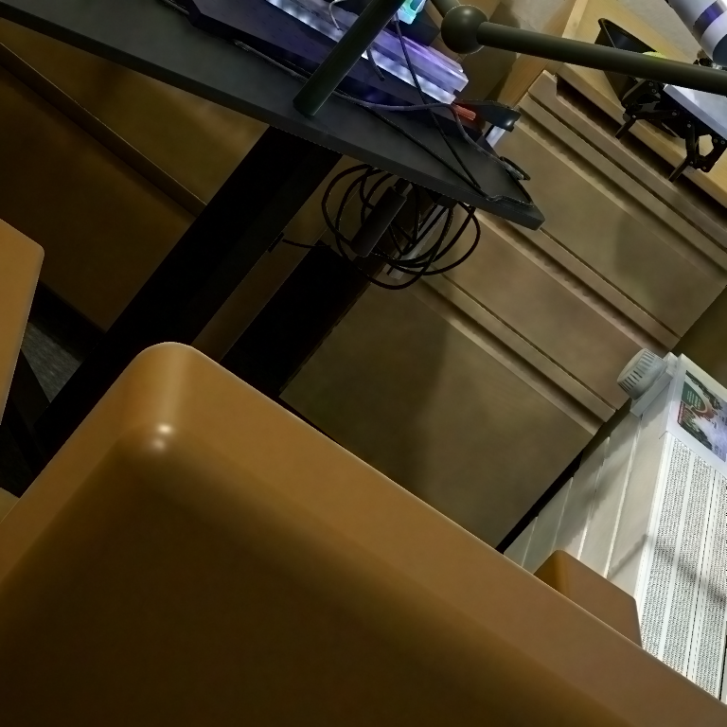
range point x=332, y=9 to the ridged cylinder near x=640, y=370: 0.71 m
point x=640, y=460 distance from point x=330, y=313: 0.96 m
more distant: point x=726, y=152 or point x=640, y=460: point x=726, y=152
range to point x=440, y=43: 3.72 m
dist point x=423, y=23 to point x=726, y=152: 0.99 m
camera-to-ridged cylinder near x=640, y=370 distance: 3.58 m
